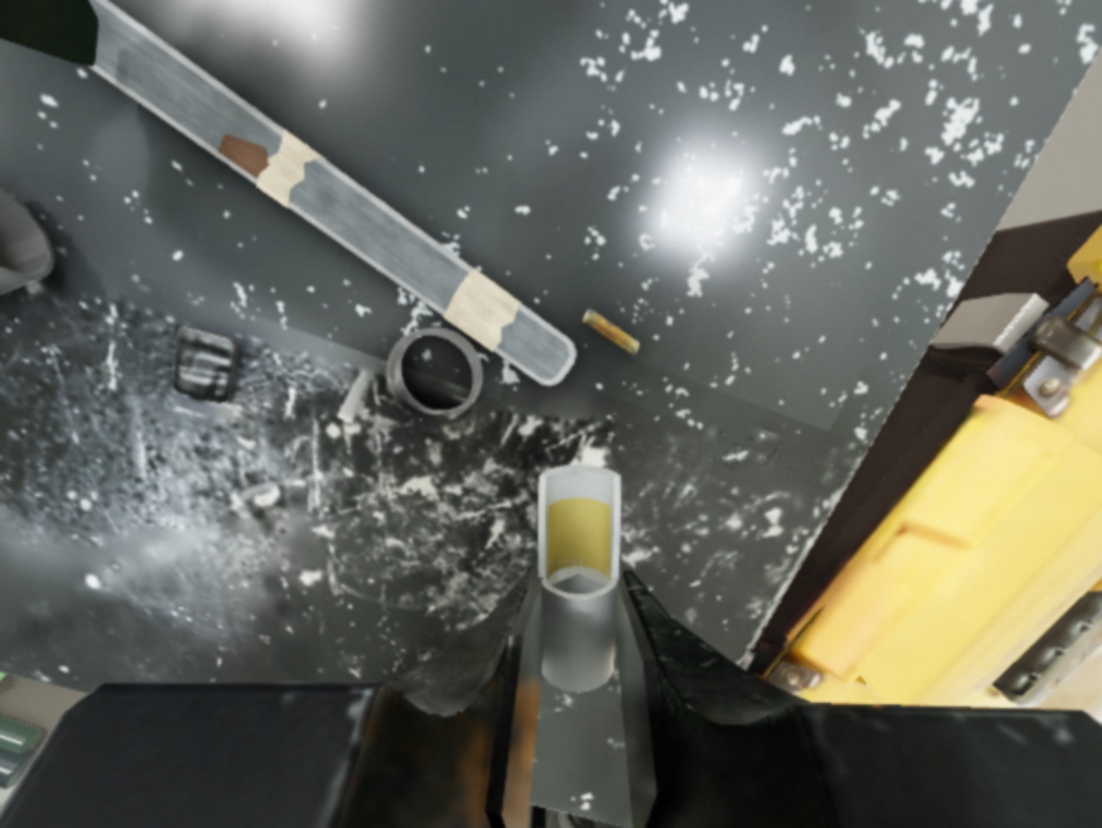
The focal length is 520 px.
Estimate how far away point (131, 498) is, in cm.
21.4
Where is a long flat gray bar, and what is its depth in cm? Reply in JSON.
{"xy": [120, 50], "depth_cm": 15.8}
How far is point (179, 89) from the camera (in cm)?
16.1
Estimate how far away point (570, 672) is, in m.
0.14
